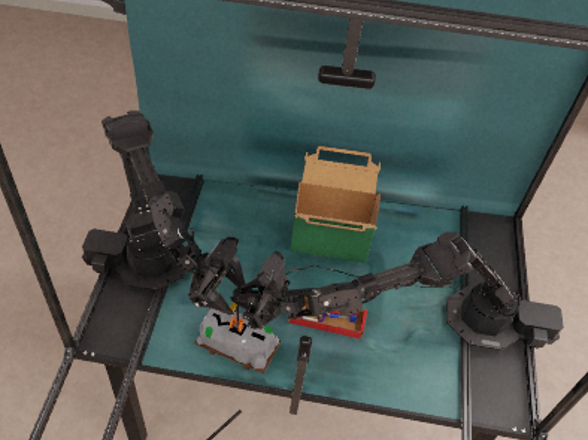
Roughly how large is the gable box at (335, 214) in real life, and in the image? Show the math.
Physical size ≈ 31.2 cm
Edge pixels: (330, 257), (345, 149)
Size in the image = √((345 − 330)² + (257 − 149)²) = 109 px
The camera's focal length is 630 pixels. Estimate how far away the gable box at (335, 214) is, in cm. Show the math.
Depth = focal length × physical size ÷ size in the image = 630 × 31.2 ÷ 109 = 180.3 cm
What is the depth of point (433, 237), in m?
1.917
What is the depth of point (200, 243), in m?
1.864
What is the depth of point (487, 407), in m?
1.582
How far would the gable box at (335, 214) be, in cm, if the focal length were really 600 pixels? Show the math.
Depth = focal length × physical size ÷ size in the image = 600 × 31.2 ÷ 109 = 171.7 cm
